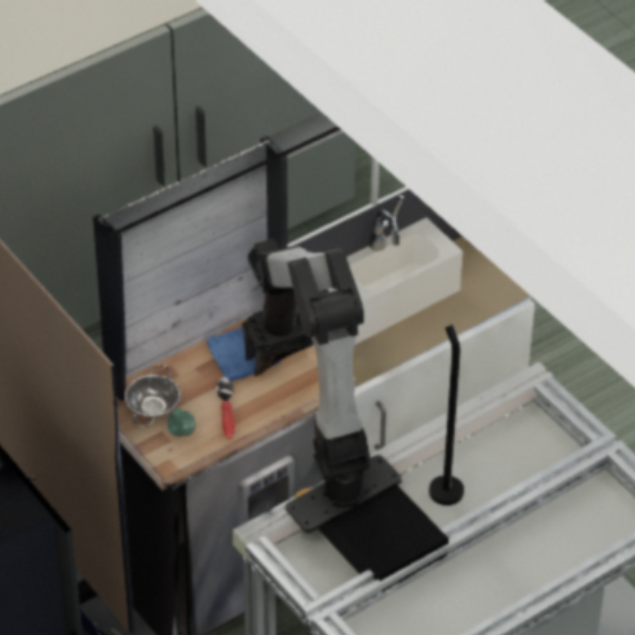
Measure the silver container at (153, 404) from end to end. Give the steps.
Physical size ≈ 8.7 cm
Edges: (131, 409), (173, 381)
Size in pixels = √((173 - 131)² + (409 - 381)²) = 50 px
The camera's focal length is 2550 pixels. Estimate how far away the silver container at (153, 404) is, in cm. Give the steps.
Distance = focal length × physical size / size in pixels = 2550 × 8.7 / 50 = 443.7 cm
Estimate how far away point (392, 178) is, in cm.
556.7
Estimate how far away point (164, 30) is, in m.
4.780
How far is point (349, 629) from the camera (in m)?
4.111
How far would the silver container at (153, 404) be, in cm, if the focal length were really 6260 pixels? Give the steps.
Distance = focal length × physical size / size in pixels = 6260 × 8.7 / 50 = 1089.2 cm
